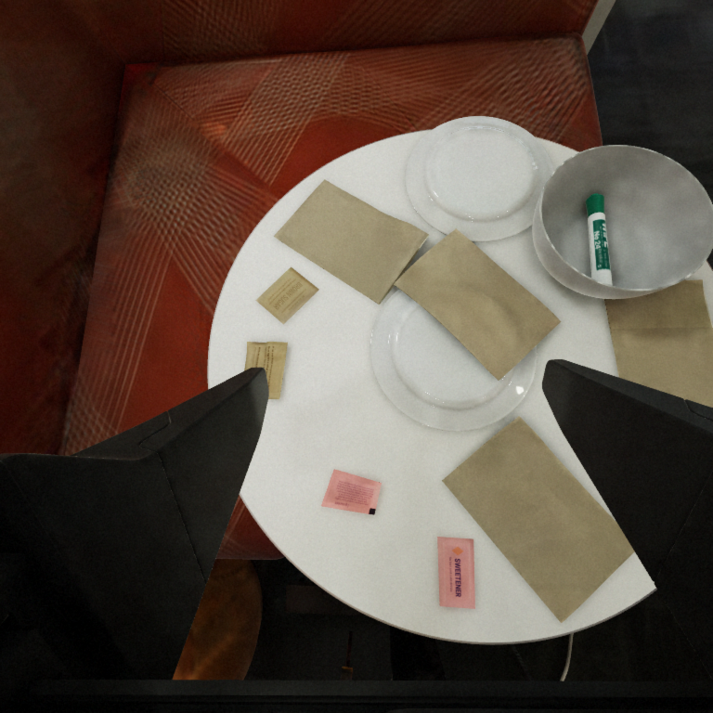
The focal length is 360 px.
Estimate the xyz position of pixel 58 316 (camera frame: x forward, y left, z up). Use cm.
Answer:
(70.5, 58.8, 8.0)

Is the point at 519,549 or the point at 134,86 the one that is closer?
the point at 519,549

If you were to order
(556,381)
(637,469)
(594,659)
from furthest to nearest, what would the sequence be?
(594,659) > (556,381) > (637,469)

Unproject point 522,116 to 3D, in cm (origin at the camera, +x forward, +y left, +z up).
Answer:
(80.2, -37.1, 53.7)

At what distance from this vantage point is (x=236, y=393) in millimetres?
90

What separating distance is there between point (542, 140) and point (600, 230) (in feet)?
0.522

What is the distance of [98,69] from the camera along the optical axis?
82.2 cm

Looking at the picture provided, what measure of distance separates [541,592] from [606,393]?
1.203 feet

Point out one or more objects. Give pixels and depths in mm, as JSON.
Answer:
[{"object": "white round plate", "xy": [467, 177], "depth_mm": 453}, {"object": "brown paper", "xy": [333, 214], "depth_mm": 466}, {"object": "pink rectangular packet", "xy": [458, 566], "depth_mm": 359}]

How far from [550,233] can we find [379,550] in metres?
0.413

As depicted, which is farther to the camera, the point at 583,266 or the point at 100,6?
the point at 100,6

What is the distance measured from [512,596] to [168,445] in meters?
0.407

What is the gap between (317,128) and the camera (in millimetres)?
822

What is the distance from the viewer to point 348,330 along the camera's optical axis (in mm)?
429

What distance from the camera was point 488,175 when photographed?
1.482 ft

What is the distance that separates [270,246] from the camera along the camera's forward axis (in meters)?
0.464

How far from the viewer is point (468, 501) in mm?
373

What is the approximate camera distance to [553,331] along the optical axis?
411mm
